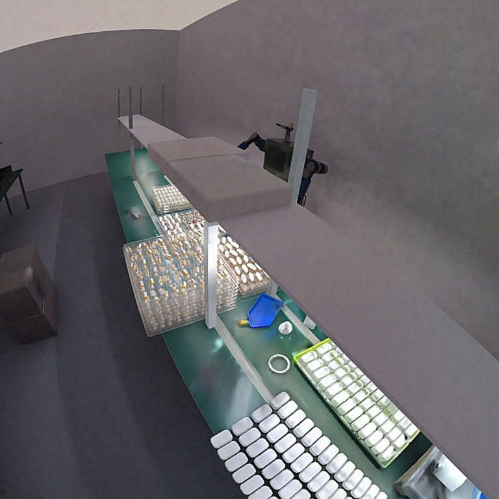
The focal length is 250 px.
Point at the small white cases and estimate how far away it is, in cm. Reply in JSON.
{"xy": [318, 370], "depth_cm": 94.3}
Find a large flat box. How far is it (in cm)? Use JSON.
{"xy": [216, 174], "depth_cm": 91.7}
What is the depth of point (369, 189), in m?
1.750
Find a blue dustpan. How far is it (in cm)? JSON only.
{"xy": [262, 308], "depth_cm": 124.3}
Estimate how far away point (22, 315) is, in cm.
134.6
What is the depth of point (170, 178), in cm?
102.4
